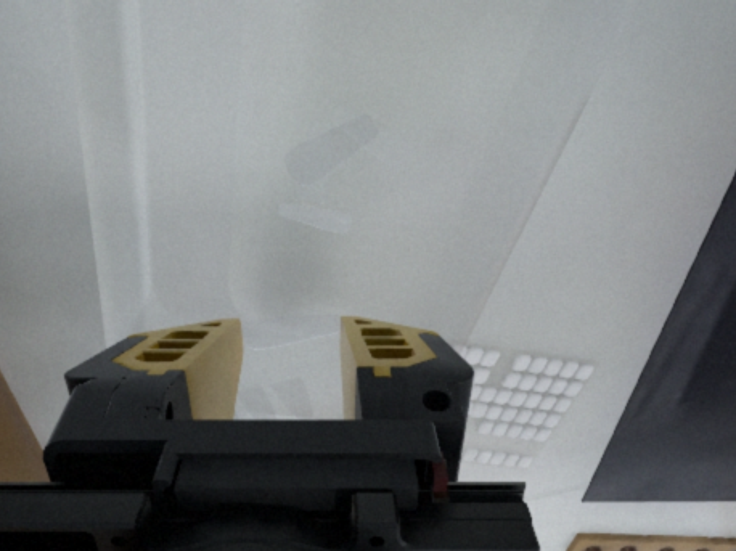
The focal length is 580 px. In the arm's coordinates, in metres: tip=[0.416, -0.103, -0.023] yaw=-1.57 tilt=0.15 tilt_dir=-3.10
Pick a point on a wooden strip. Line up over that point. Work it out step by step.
Wooden strip: at (722, 545)
Going straight down, the gripper lands at: (297, 260)
Offset right in the picture ≈ 0.251 m
Offset up in the picture ≈ -0.212 m
Picture right, in the arm's axes = (cos(yaw), sin(yaw)) = (cos(-1.57), sin(-1.57)) = (0.001, -1.000)
Picture up, in the arm's axes = (-sin(yaw), cos(yaw)) = (1.000, 0.001)
Move = offset right · picture right + offset up · picture up = 0.251 · (0.001, -1.000) + (-0.212) · (1.000, 0.001) = (-0.212, -0.251) m
Goal = tip + move = (0.416, -0.103) + (-0.212, -0.251) = (0.204, -0.354) m
Distance to move = √((-0.212)² + (-0.251)²) = 0.329 m
Lined up before moving (within 0.02 m)? 0.329 ≥ 0.02, so no
